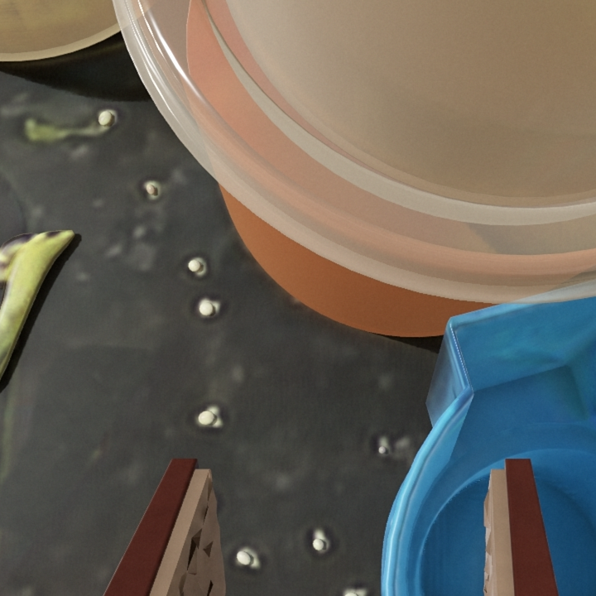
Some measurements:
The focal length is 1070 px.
Please report the left/right offset of the green vegetable scrap located at column 23, row 281 from the gripper. Use m. Tell me briefly. Answer: Looks like 0.10 m to the left.
how far do I still have to push forward to be even with the green vegetable scrap located at column 23, row 281
Use m. Tell me briefly. Answer: Roughly 0.13 m ahead of the tips.
